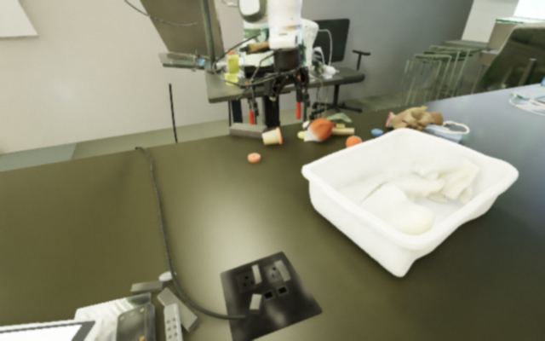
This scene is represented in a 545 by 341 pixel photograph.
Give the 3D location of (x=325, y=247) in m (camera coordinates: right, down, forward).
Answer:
(0.101, 0.147, 0.501)

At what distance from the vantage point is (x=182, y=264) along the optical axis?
47.8 centimetres

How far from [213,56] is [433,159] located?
3.394ft

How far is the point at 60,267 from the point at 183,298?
254mm

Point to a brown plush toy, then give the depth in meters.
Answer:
(407, 120), 0.814 meters

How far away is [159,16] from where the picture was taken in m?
1.54

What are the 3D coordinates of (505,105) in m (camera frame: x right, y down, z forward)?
(0.967, -0.270, 1.092)

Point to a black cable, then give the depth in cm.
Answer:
[166, 241], 50.4 cm

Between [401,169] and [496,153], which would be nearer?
[401,169]

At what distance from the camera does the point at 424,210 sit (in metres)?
0.41

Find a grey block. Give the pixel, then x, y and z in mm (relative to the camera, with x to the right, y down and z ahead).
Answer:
[259, 130], at (-44, -133, 882)

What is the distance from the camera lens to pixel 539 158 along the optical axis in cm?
74.4

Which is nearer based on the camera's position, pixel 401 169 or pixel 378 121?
pixel 401 169

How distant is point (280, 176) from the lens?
707mm

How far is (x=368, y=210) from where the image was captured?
1.584 ft

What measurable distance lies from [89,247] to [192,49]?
133.4cm

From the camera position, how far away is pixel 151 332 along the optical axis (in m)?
0.37

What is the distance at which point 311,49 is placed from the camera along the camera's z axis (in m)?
1.07

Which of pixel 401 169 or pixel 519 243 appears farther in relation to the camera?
pixel 401 169

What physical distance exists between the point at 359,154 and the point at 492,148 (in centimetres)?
49.1
